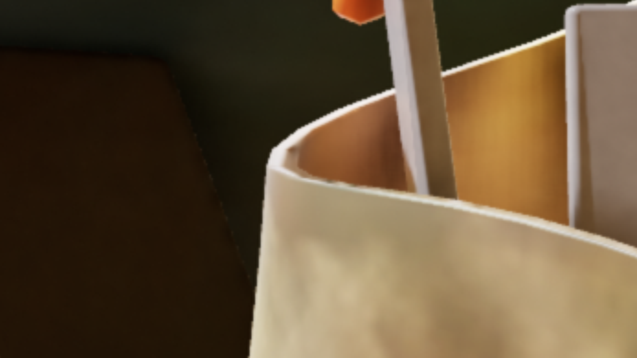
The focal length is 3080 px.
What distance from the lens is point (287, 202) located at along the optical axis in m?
0.269

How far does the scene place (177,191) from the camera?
0.365 metres

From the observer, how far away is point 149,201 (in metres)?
0.365

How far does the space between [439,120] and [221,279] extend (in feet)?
0.282

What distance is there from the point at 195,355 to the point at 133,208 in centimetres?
1.9

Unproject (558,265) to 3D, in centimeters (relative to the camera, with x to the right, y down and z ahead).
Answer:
(1.9, 0.7, 24.6)

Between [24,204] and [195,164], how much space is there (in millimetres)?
21

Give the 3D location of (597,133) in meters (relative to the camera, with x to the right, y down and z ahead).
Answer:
(0.027, -0.004, 0.294)

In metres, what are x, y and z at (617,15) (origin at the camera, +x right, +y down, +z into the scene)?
(0.029, -0.016, 0.294)

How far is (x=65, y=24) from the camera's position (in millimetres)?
362

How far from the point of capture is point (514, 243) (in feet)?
0.818

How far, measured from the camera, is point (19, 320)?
36.9 cm

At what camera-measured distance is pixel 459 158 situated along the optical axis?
0.301m

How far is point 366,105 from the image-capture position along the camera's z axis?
29.3 centimetres

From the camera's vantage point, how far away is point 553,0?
1.148 ft

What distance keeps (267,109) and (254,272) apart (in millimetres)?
33
